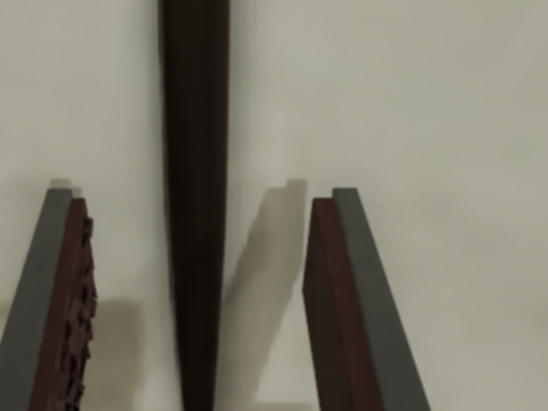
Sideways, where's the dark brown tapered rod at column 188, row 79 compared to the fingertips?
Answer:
Just about 2 millimeters left.
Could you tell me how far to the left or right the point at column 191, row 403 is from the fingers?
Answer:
2 millimeters left or so.
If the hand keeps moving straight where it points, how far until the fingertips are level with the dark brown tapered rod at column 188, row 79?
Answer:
Looks like 17 millimeters.
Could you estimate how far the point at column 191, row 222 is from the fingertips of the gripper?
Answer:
Something like 16 millimeters.
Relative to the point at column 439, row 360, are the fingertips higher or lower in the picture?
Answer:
In the picture, the fingertips appear higher than the point at column 439, row 360.
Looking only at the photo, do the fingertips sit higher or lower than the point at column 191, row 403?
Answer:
The fingertips are higher in the photo.
